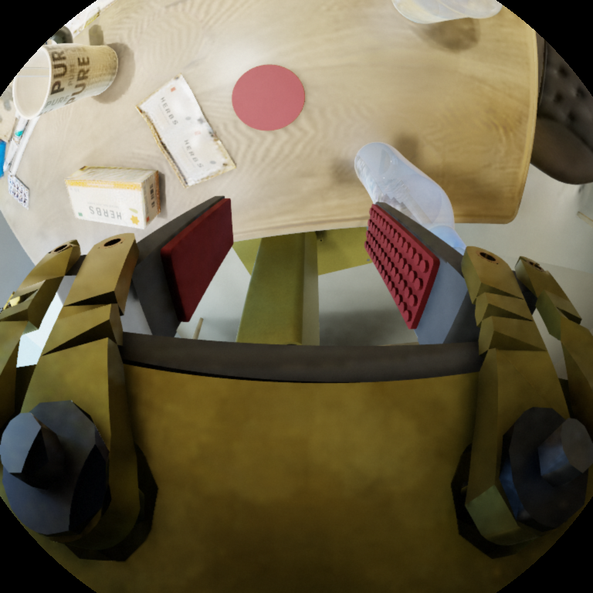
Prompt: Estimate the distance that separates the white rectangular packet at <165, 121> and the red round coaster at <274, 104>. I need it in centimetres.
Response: about 14.6 cm

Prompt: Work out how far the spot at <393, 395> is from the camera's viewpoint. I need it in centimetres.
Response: about 2.1 cm

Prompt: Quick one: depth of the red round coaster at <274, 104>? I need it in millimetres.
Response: about 232 mm

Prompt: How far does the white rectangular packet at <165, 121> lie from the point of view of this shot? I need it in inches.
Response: about 9.2 in

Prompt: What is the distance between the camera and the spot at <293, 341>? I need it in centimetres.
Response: about 42.0 cm

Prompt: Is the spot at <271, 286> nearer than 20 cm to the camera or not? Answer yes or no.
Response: no

